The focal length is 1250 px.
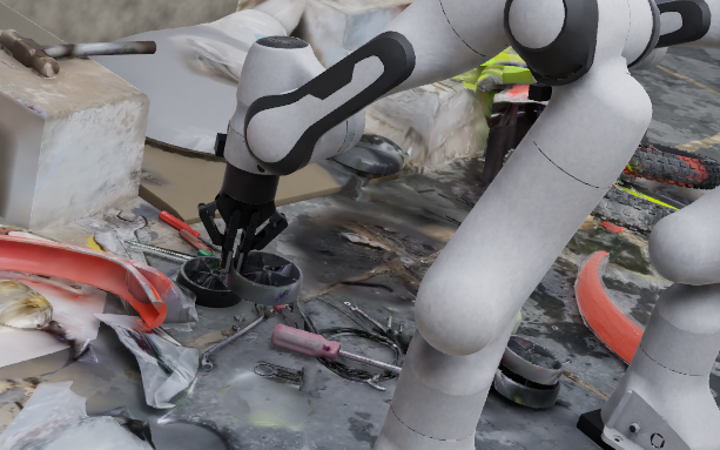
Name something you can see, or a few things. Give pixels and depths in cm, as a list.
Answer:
- long pink handled screwdriver (314, 347): 189.4 cm
- gray wheel (286, 282): 178.1 cm
- red curved fender (36, 257): 189.8 cm
- hammer (28, 55): 208.7 cm

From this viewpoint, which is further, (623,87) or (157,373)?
(157,373)

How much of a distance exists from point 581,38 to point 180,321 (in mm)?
863

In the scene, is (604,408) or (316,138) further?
(604,408)

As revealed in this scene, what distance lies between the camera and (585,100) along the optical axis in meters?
1.324

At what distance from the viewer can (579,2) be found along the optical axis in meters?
1.273

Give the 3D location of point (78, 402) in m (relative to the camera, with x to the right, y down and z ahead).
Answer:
(-0.357, 0.225, 1.581)

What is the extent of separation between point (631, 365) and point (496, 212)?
2.012 feet

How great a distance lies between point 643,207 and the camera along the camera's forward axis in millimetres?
2382

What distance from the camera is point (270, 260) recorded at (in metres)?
1.831

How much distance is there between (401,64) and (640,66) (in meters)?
0.629

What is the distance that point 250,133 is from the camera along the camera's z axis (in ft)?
5.002

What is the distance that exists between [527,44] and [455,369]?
0.411 metres

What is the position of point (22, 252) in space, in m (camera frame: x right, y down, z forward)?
(-0.511, 0.041, 1.892)

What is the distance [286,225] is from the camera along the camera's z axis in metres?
1.741

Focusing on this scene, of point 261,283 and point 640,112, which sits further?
point 261,283

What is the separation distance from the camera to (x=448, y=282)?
137.2 cm

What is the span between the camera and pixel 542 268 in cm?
140.2
